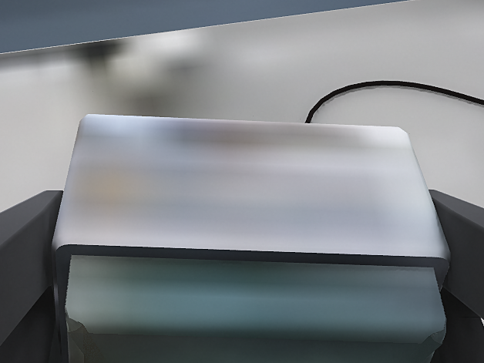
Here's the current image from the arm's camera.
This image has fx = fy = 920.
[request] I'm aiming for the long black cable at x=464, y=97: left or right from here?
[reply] Should be right.
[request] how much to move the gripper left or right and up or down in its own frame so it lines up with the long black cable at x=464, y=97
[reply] Move the gripper 12.4 centimetres right and 11.7 centimetres down.
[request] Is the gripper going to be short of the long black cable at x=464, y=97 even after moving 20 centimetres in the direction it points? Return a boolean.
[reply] true
